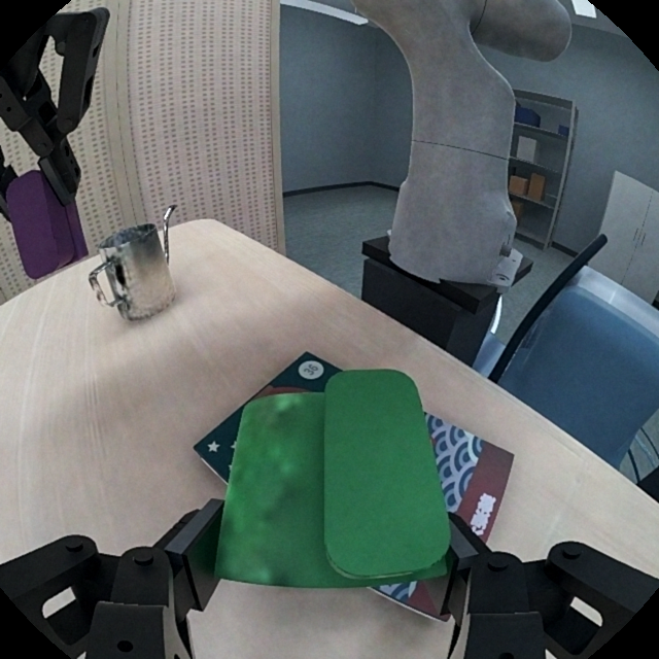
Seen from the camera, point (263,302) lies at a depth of 271 millimetres.
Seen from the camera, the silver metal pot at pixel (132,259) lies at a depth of 213 millimetres.
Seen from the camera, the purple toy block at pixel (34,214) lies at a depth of 85 millimetres.
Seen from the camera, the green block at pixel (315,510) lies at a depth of 64 millimetres.
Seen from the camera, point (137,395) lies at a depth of 175 millimetres.
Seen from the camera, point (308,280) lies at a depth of 305 millimetres.
